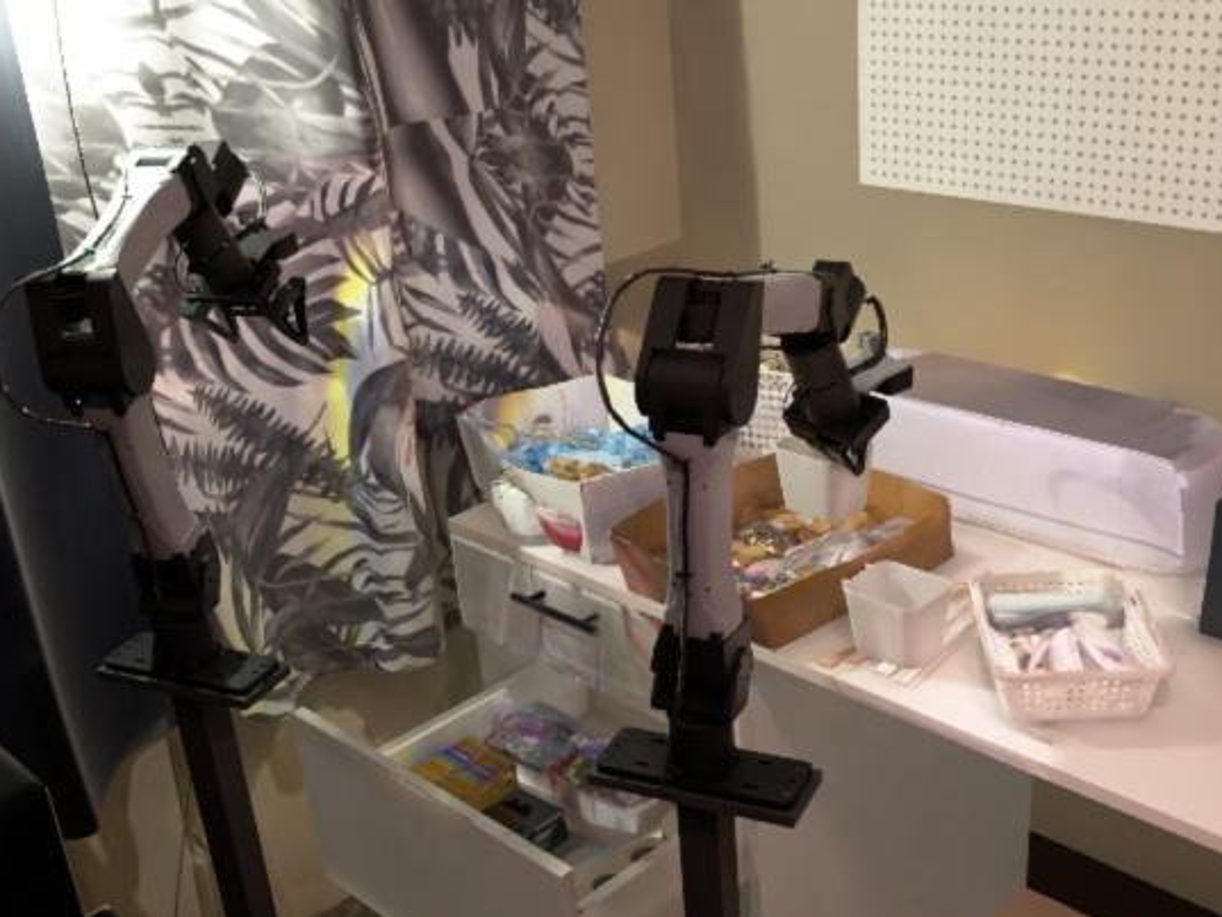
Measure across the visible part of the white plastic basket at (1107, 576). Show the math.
True span ≈ 17.6 cm
Opposite edges: (985, 649), (1162, 640)
Apparent span = √((1162 - 985)² + (649 - 640)²) = 177 px
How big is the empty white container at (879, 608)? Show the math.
True span ≈ 10.2 cm
Opposite edges: (848, 615), (948, 615)
Apparent span = 948 - 848 = 100 px
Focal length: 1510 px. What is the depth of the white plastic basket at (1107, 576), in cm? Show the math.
Distance from the camera = focal length × true span / apparent span = 1510 × 17.6 / 177 = 150.1 cm
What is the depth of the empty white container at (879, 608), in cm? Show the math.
Distance from the camera = focal length × true span / apparent span = 1510 × 10.2 / 100 = 154.0 cm
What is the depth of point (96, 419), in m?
1.510
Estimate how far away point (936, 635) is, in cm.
157.5
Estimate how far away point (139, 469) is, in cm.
154.5
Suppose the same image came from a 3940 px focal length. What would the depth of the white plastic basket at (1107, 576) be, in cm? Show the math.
Distance from the camera = focal length × true span / apparent span = 3940 × 17.6 / 177 = 391.8 cm
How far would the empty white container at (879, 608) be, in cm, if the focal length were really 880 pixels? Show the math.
Distance from the camera = focal length × true span / apparent span = 880 × 10.2 / 100 = 89.8 cm
